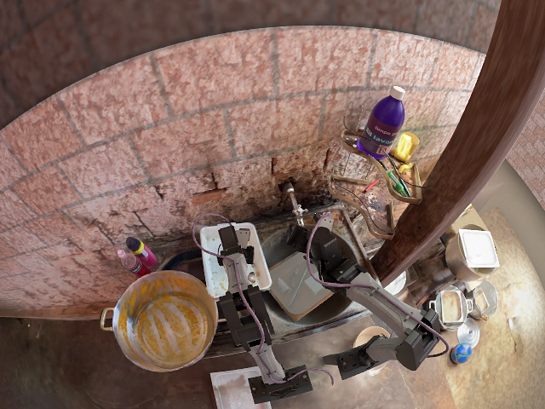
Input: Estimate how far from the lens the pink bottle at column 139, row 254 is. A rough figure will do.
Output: 83 cm
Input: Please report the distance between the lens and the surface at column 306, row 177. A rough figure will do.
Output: 92 cm
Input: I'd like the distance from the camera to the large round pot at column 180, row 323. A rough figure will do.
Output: 81 cm
